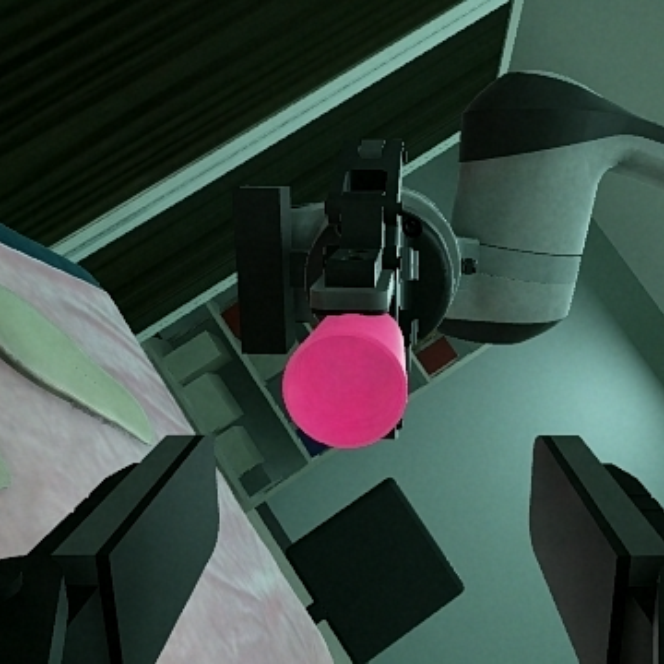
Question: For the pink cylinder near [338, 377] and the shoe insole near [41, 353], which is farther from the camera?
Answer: The farther one is the shoe insole.

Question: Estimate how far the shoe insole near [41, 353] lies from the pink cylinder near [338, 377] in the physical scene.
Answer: About 0.492m.

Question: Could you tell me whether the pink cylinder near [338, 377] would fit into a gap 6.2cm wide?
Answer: Yes

